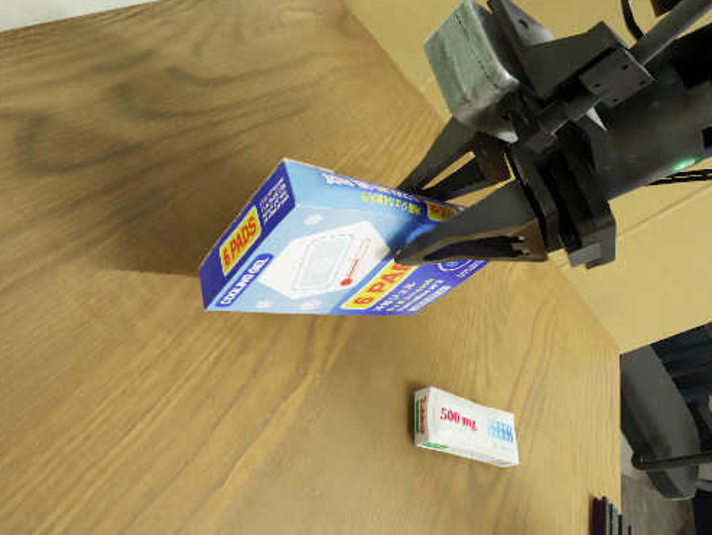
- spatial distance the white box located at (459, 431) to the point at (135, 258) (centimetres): 31.3
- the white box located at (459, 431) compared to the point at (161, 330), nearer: point at (161, 330)
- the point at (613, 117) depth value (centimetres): 20.3
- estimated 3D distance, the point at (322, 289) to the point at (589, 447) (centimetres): 53.7
